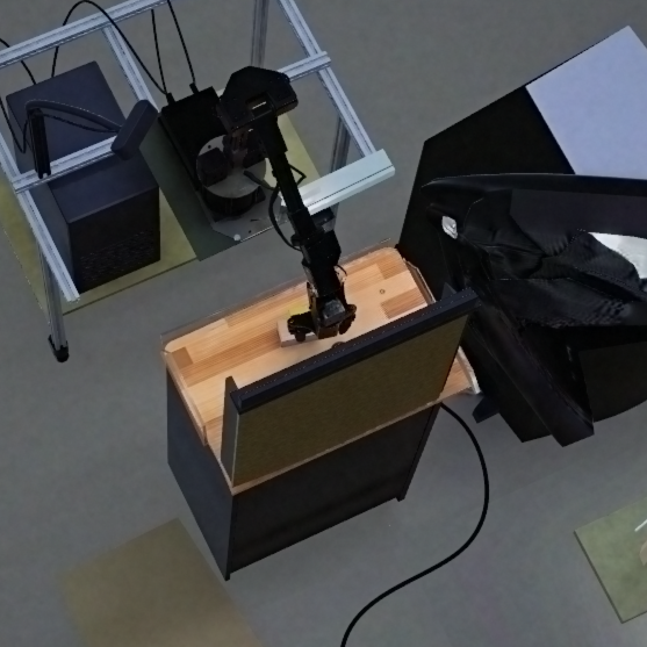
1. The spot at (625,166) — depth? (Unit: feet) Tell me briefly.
From the lens, the spot at (625,166) is about 10.7 feet away.
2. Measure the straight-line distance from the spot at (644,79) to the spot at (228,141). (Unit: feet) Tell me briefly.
The real-world distance between the spot at (644,79) and the spot at (228,141) is approximately 2.5 feet.
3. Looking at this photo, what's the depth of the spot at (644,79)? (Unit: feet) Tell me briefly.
The camera is separated from the spot at (644,79) by 10.9 feet.
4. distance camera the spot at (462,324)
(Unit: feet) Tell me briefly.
Measured from the camera, the spot at (462,324) is 9.0 feet away.
